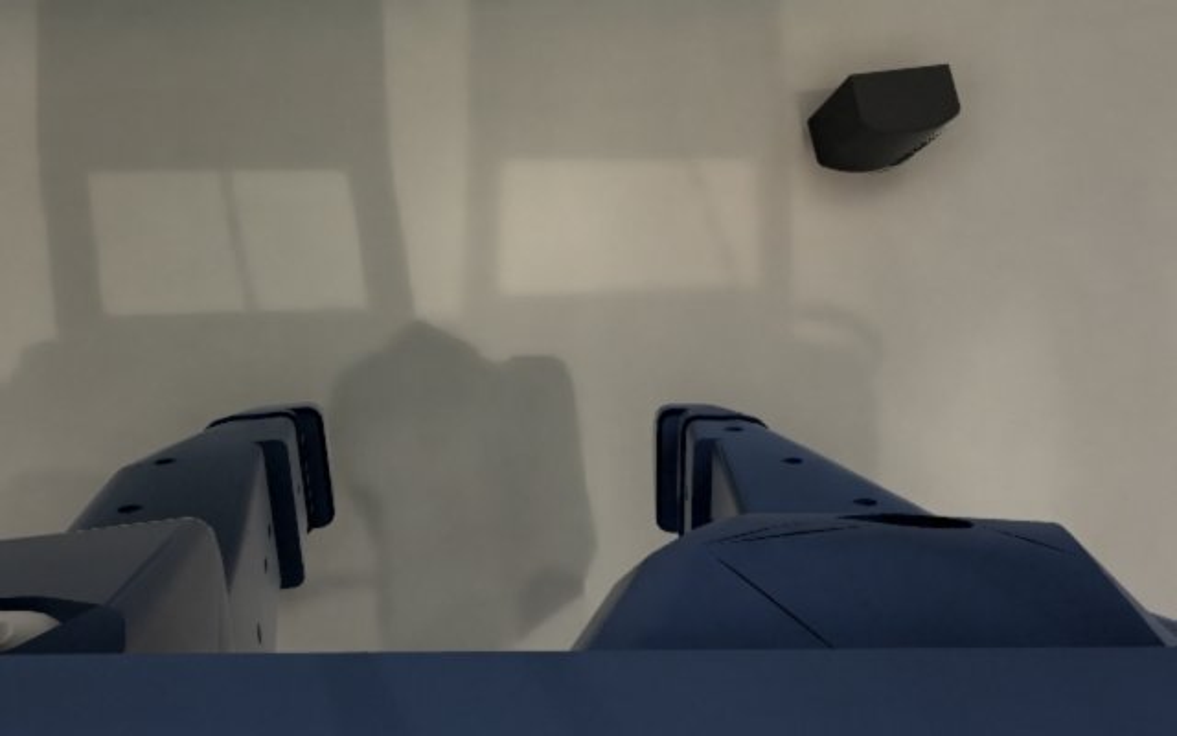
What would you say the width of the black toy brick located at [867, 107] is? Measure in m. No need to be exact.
0.02 m
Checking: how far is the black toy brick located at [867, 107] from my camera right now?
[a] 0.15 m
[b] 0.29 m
[a]
